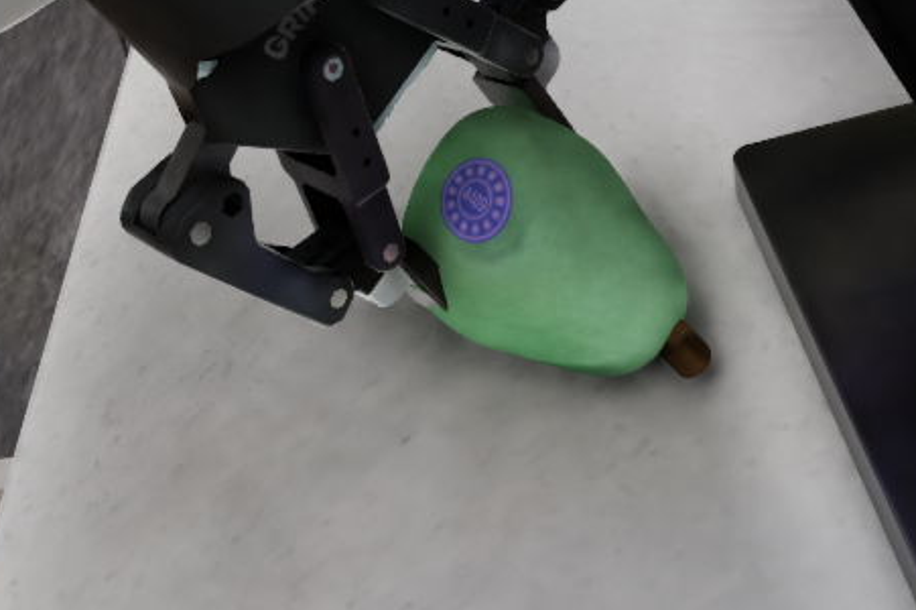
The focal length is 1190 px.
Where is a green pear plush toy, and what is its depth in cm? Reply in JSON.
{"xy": [482, 206], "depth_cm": 31.2}
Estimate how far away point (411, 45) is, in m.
0.300
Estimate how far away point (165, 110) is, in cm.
47.0
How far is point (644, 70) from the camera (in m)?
0.411
